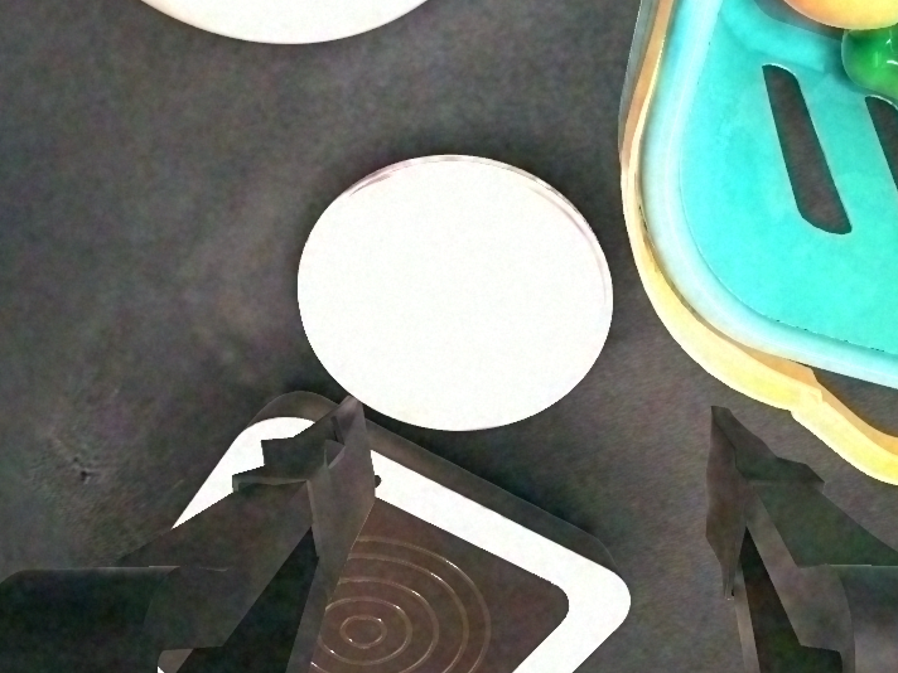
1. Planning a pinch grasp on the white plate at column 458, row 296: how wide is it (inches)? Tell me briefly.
I'd say 3.9 inches.
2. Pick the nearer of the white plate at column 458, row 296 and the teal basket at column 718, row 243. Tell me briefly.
Going with the teal basket.
